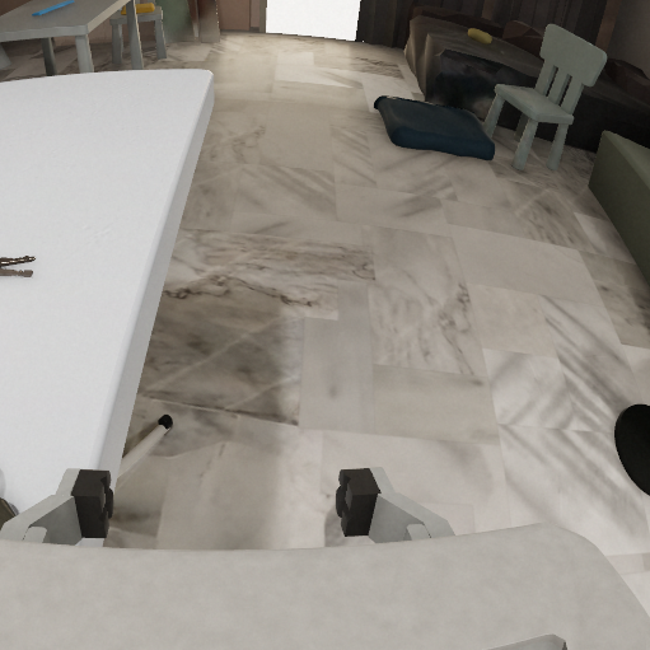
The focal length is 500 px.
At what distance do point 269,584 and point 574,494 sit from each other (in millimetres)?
1221

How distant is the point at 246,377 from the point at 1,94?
0.821 metres

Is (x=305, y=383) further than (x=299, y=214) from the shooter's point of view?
No

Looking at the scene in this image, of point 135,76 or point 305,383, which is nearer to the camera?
point 135,76

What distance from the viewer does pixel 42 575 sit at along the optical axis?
88mm

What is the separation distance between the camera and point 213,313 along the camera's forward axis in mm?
1279

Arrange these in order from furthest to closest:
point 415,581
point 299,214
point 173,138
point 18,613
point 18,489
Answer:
point 299,214, point 173,138, point 18,489, point 415,581, point 18,613

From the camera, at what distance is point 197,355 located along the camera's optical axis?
3.874ft

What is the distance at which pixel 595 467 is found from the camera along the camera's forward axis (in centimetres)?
114.6

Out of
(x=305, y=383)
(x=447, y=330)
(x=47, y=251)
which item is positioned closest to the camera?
(x=47, y=251)

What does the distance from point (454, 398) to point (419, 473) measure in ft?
0.781

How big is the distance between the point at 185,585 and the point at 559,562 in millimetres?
94

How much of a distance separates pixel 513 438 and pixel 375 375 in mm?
381

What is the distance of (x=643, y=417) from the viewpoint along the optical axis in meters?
1.248

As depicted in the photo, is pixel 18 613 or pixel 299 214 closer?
pixel 18 613

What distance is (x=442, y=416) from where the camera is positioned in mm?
1175

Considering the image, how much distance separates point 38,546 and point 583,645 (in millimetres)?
130

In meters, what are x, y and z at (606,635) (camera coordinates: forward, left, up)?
(0.086, -0.067, -0.065)

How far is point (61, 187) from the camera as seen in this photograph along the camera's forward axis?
1.163 feet

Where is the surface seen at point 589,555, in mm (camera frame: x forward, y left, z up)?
(112, -74, -58)

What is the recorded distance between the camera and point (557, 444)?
1.174 m

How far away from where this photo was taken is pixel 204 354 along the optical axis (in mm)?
1186

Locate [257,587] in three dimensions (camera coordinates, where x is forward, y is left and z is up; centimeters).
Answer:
(9.8, 1.3, -5.7)
